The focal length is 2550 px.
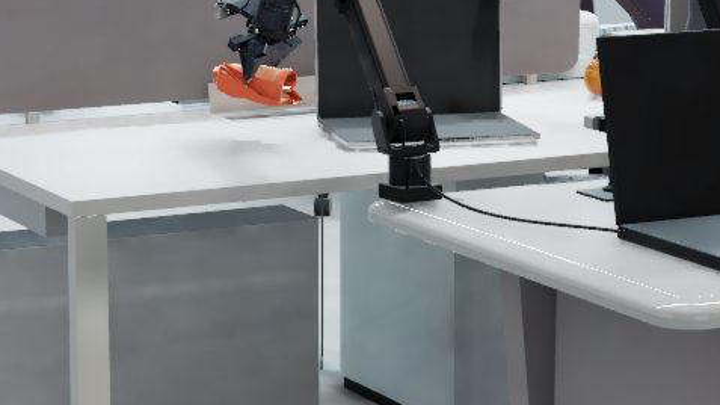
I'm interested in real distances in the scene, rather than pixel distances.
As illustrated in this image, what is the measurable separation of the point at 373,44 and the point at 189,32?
33.71 inches

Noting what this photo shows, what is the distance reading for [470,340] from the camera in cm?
508.6

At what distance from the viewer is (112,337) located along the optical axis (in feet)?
14.505

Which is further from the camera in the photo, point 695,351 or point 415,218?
point 415,218

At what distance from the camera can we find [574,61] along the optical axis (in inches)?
190.54

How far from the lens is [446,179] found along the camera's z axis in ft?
12.942

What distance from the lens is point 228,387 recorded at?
454.4 cm

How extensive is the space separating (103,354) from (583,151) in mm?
863

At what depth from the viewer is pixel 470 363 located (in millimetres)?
5095

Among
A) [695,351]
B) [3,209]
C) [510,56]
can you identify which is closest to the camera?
[695,351]

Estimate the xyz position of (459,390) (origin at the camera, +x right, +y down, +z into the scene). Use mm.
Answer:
(199, 375, 5094)

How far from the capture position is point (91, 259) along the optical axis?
12.110ft

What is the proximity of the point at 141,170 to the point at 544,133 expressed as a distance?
727 mm

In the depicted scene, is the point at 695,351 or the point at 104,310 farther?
the point at 104,310

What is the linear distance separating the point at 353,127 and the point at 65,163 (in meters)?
0.511

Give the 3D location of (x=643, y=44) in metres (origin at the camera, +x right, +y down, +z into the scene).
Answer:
(0.376, -0.209, 3.400)

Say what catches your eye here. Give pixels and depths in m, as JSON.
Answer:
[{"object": "orange rag", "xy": [272, 88], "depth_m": 4.095}]

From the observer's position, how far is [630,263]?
126.83 inches
